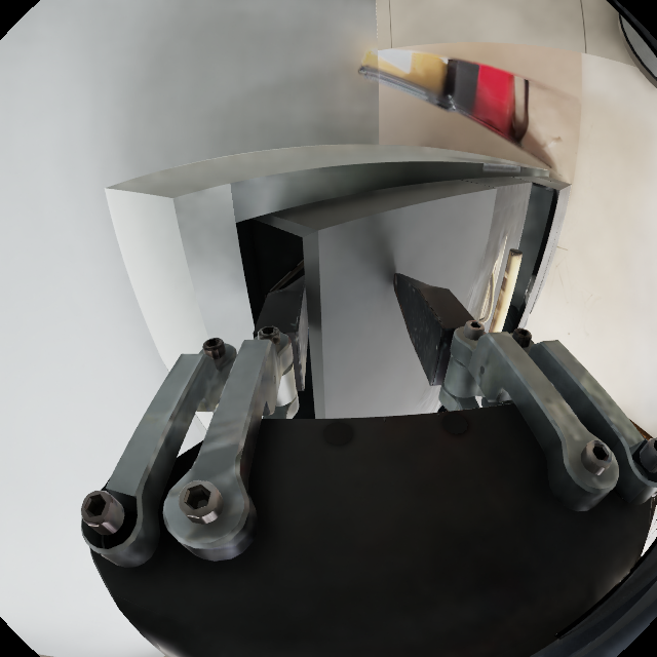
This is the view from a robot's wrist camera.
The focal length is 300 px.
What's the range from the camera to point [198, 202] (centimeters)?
8 cm
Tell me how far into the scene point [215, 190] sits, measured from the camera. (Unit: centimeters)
8 cm
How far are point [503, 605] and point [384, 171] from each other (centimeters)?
16 cm
